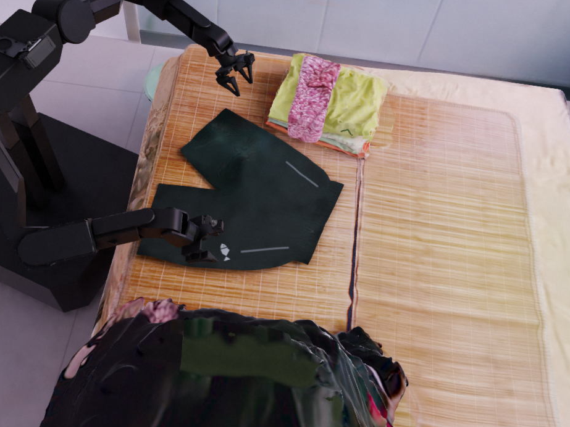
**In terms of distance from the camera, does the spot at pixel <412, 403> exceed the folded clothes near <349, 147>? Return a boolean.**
false

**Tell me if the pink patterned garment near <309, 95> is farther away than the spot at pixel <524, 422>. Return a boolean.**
true

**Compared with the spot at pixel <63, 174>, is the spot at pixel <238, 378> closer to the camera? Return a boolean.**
true

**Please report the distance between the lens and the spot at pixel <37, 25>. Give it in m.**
roughly 1.43 metres

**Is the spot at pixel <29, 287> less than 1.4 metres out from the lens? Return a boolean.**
false

